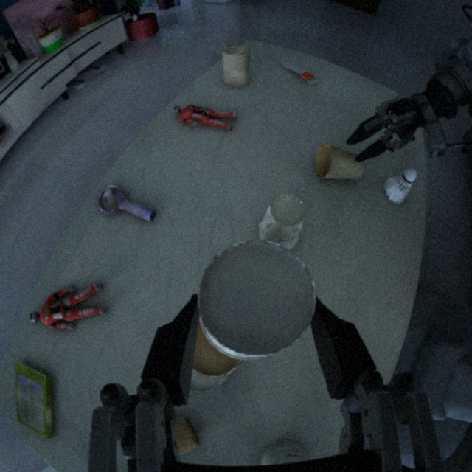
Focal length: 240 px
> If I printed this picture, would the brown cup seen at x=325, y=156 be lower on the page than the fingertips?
no
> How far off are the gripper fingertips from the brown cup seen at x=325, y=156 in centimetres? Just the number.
42.8
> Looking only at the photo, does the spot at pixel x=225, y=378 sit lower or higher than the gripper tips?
lower
